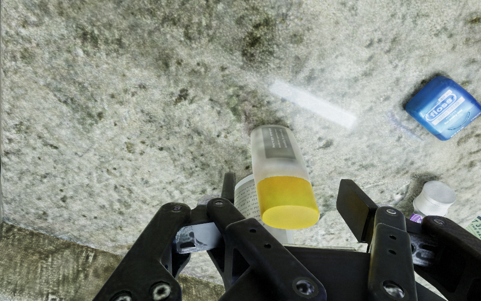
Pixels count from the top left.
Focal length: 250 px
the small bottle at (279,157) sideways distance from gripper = Left 0.001 m.
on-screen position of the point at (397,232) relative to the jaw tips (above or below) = Below.
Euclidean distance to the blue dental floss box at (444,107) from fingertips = 0.161 m.
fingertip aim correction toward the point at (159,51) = Left 0.099 m and up 0.086 m.
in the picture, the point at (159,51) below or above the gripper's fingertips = Above.
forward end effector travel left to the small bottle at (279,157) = 0.022 m.
